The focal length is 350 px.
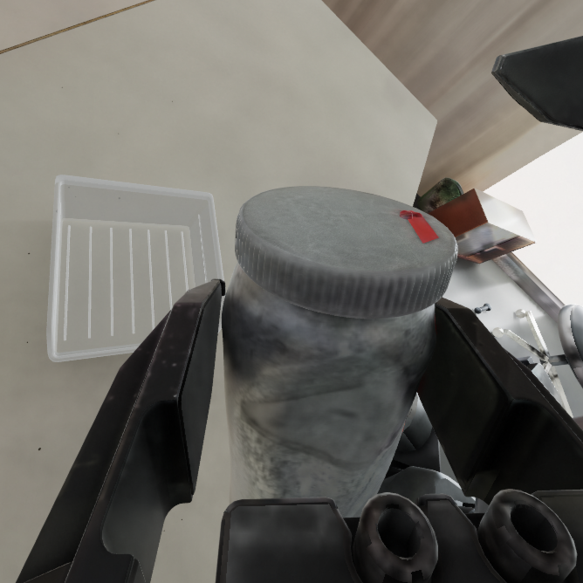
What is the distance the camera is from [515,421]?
66mm

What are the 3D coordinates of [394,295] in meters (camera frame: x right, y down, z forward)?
(0.018, -0.001, 0.062)

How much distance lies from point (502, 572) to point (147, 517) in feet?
0.167

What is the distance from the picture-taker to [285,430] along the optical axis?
89 millimetres

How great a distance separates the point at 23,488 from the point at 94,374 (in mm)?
58

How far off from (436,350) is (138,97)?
32.3 cm

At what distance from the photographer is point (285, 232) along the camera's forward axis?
68mm

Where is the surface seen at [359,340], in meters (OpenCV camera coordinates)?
(0.013, 0.007, 0.069)

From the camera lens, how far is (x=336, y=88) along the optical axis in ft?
1.493

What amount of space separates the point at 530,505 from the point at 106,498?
0.144ft

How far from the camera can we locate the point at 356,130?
45.0 cm

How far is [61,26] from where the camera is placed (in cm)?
25.7

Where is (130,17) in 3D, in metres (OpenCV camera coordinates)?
(-0.161, -0.279, 0.298)

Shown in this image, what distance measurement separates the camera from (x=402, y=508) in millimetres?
29

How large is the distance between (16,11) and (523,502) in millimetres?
402

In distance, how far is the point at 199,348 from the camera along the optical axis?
0.239 ft

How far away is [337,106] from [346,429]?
0.466 metres

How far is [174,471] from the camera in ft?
0.223
